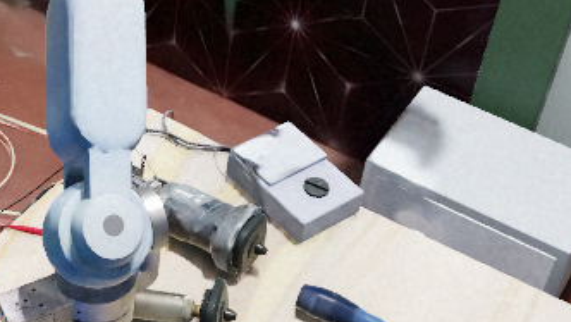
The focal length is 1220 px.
The camera's distance to the blue handled screwdriver at [329, 303] comes out to 1.43 meters.
Seen from the camera, of the grey box at [306, 173] and the spot at [136, 231] the further one is the grey box at [306, 173].
In terms of distance to the camera, between the rotor at [147, 309] and the spot at [509, 88] the larger belongs to the spot at [509, 88].
The depth of the spot at [234, 24] is 2.37 meters.
The blue handled screwdriver at [329, 303] and the spot at [405, 200] are 0.64 meters apart.
The spot at [497, 16] appears at a camera distance of 2.07 meters.
The range from the camera to the spot at [425, 267] is 1.54 meters.
In this image, the depth of the spot at [566, 248] is roughly 1.94 meters.
